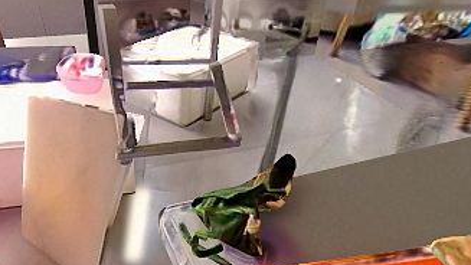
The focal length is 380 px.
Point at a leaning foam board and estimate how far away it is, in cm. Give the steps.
Pixel: (77, 137)
Edge pixels: (54, 260), (86, 103)
Size in pixels = sqrt((86 - 54)**2 + (260 - 103)**2) = 160 px
Actual size ~ 44.4 cm
Depth = focal length * actual size / size in pixels = 380 * 44.4 / 160 = 105.5 cm
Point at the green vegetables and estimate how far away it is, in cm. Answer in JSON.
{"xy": [221, 213], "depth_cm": 44.7}
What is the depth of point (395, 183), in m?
0.559
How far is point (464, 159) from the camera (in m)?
0.621
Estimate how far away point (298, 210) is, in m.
0.501
